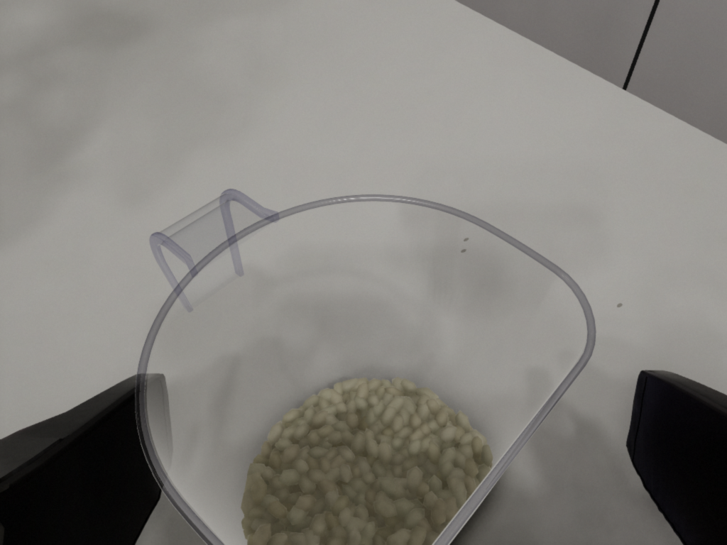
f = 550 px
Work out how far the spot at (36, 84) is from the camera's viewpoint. around 0.290 m
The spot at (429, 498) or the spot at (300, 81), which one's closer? the spot at (429, 498)
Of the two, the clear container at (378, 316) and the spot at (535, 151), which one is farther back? the spot at (535, 151)
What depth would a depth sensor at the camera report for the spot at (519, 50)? around 0.309 m
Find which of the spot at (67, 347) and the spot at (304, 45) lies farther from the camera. the spot at (304, 45)
